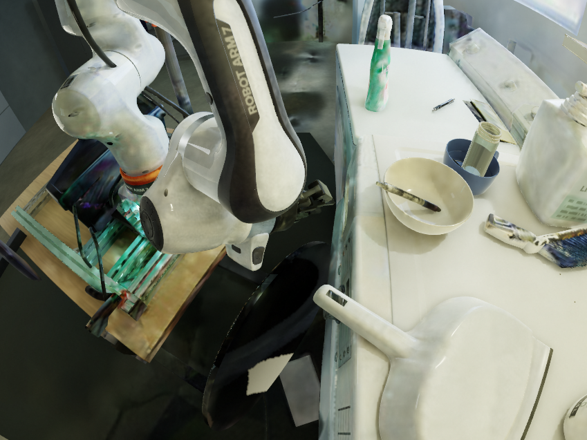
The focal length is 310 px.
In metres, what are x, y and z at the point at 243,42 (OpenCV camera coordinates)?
(-0.037, -0.143, 0.219)

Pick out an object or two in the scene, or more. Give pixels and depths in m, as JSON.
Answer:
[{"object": "white dustpan", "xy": [442, 398], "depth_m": 0.255}, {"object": "translucent jar", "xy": [473, 161], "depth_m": 0.486}, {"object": "small white detergent bottle", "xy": [582, 423], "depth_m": 0.200}]

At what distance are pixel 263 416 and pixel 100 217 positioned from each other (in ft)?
3.395

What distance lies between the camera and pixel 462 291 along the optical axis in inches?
14.97

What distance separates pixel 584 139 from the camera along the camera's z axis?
32.0 cm

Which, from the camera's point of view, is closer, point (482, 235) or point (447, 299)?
point (447, 299)

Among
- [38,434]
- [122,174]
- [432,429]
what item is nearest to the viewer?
[432,429]

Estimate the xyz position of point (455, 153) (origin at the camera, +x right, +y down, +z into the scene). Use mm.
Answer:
(313, -136, 540)

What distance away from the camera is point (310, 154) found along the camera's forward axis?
2.181 metres

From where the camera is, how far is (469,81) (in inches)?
38.14

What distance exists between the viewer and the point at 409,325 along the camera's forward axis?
0.354 metres

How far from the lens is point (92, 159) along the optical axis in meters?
0.626

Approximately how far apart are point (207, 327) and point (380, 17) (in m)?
1.426

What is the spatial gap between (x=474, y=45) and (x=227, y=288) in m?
1.600

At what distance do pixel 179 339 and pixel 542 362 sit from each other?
1.458 metres

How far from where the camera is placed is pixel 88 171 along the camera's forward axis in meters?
0.576

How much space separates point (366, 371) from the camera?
0.321m

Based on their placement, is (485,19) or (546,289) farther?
(485,19)
